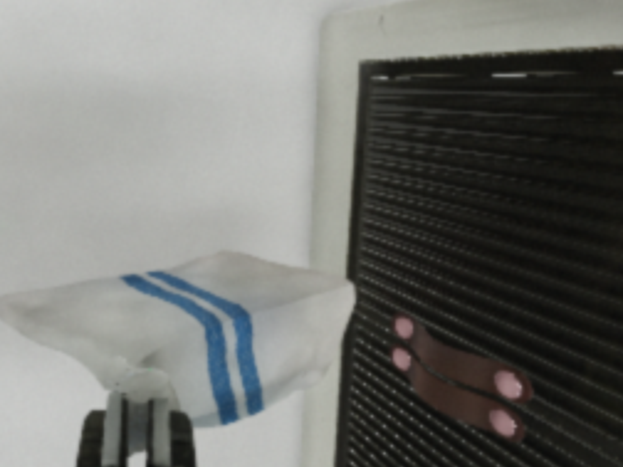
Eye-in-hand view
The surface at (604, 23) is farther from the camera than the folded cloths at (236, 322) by 8.3 centimetres.
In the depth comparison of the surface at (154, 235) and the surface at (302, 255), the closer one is the surface at (154, 235).
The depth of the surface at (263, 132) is 43.1 centimetres.
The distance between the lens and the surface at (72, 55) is 32.2 centimetres.
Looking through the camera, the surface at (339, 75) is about 42.7 centimetres away.
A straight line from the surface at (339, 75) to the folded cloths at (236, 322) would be 27.5 centimetres long.
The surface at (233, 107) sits 40.9 centimetres from the camera.
